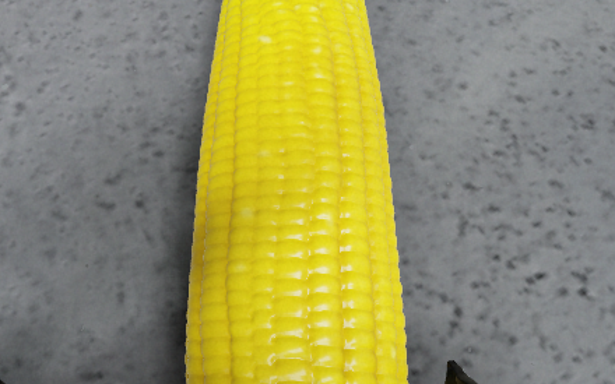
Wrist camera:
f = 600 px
Does the gap between the lens and the yellow corn at (288, 16) exceed 300 millimeters? Write 1 for yes and 0 for no. Answer: 0
How far away from the viewer does point (211, 76) sit? Answer: 148 millimeters
Which is further off, point (95, 351) or point (470, 46)? Answer: point (470, 46)
